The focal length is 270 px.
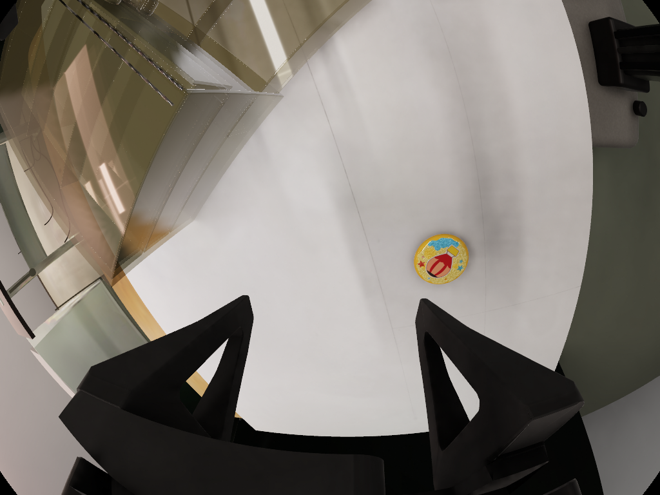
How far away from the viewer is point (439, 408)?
0.084 meters

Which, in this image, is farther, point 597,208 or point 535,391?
point 597,208

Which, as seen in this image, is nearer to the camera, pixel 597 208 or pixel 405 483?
pixel 597 208

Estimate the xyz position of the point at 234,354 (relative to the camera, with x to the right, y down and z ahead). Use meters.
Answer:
(-0.039, 0.043, 0.100)

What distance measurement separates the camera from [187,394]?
3.824 ft

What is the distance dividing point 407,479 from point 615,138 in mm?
1324

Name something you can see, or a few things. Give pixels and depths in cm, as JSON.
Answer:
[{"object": "round yellow badge", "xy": [450, 262], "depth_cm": 19.3}]

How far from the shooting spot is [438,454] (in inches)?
2.91

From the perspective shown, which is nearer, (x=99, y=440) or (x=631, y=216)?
(x=99, y=440)

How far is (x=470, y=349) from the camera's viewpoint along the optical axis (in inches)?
2.56

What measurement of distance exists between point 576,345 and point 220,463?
5.224 feet

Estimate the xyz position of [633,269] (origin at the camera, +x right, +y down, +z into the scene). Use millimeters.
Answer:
(1356, 99, 677)

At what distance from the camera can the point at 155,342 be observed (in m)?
0.064

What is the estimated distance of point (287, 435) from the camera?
1146 mm

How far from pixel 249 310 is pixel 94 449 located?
8.7 centimetres

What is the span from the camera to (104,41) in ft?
0.206

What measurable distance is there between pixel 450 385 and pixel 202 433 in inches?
3.54

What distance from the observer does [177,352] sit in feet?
0.201
